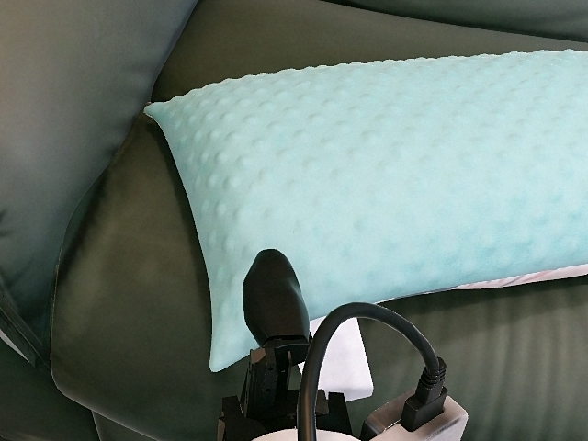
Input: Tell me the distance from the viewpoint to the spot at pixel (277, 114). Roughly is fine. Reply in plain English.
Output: Looking through the camera, the spot at pixel (277, 114) is about 0.49 m away.
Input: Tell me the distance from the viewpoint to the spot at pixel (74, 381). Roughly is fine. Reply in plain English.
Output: Looking through the camera, the spot at pixel (74, 381) is about 0.54 m away.
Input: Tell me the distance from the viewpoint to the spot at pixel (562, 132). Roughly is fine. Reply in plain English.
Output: Looking through the camera, the spot at pixel (562, 132) is about 0.51 m away.
